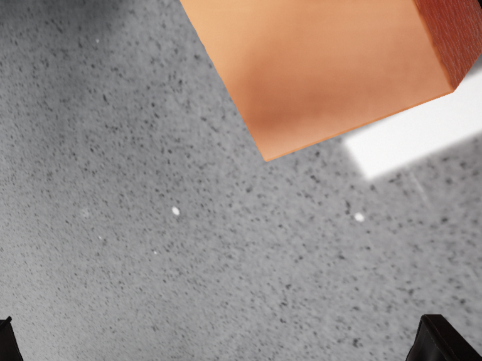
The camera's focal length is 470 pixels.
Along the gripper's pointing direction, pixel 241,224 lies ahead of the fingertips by 132 millimetres.
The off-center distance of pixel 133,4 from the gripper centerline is 47 millimetres left.
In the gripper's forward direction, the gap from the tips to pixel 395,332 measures 85 millimetres.
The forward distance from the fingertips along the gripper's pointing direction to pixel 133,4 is 161 millimetres.
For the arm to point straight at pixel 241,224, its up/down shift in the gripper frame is 51 millimetres down.
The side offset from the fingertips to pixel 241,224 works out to 6 millimetres right.
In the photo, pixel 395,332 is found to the right of the gripper.
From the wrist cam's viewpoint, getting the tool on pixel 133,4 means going up.
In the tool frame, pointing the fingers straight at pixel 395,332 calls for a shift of 83 millimetres right and 84 millimetres down.
